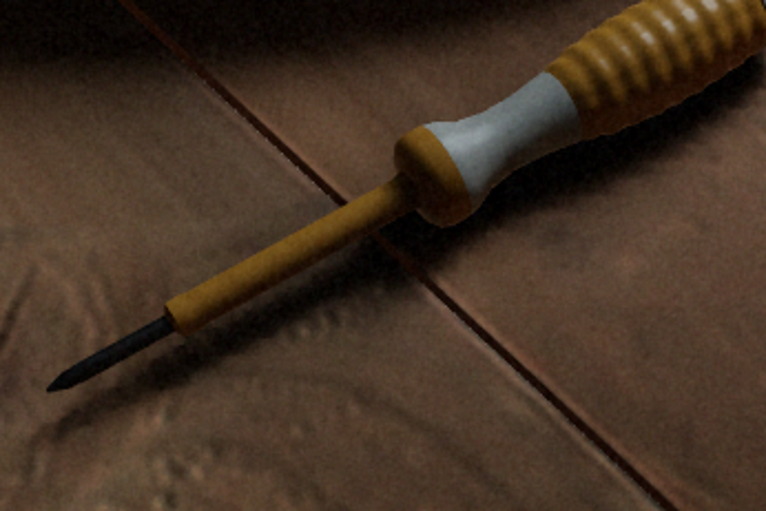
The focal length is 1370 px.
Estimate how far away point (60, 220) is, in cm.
22.7
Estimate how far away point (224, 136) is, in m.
0.236
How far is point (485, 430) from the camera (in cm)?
20.6
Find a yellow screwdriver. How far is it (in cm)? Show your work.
Position in the image: (594, 74)
Endpoints: (398, 139), (446, 225)
Span in pixels = sqrt((446 - 398)^2 + (225 - 139)^2) = 98 px
Real span: about 1.5 cm
Depth = focal length * real span / span in pixels = 1370 * 1.5 / 98 = 21.0 cm
